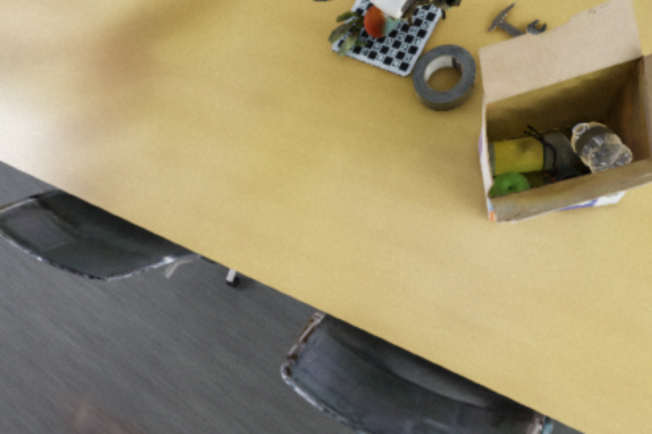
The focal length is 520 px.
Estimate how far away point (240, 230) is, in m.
1.26
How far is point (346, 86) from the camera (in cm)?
119.8
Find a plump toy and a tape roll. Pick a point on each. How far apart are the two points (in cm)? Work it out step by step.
Plump toy: at (380, 21), depth: about 111.2 cm
Tape roll: at (449, 56), depth: about 107.9 cm
Offset across the image: about 16.4 cm
Depth offset = 111.2 - 107.9 = 3.3 cm
Total distance = sqrt(offset across the image^2 + depth offset^2) = sqrt(16.4^2 + 3.3^2) = 16.7 cm
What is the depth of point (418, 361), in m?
1.21
